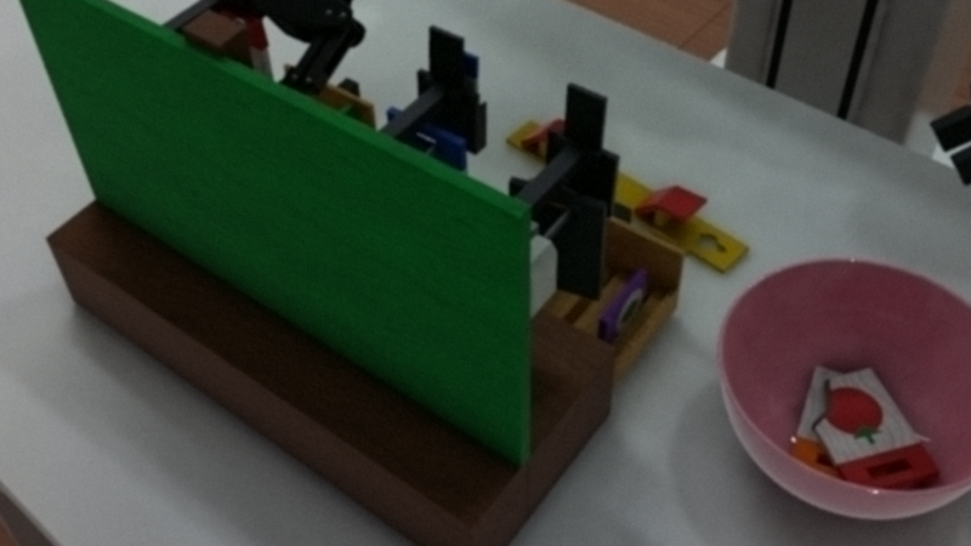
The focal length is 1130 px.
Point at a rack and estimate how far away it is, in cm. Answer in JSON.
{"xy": [379, 267], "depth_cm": 54.5}
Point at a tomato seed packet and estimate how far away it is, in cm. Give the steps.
Position in the image: (855, 413)
Endpoints: (826, 379), (899, 486)
Size in pixels = √((899 − 826)² + (486 − 379)²) = 130 px
True size ≈ 7.0 cm
Depth = focal length × true size / size in pixels = 1130 × 7.0 / 130 = 60.8 cm
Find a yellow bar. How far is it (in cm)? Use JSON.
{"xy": [662, 212], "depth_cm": 75.1}
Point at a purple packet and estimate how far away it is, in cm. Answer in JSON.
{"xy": [628, 296], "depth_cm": 66.7}
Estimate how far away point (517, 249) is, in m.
0.459
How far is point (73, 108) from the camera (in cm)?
67.5
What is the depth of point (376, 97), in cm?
88.9
